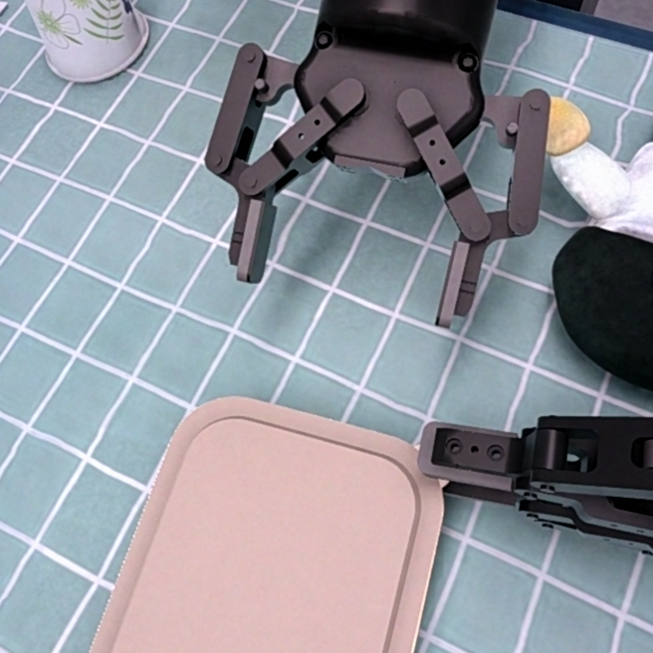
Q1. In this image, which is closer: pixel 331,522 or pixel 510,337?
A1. pixel 331,522

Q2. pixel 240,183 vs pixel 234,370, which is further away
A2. pixel 234,370

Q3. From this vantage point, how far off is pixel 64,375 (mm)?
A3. about 383 millimeters

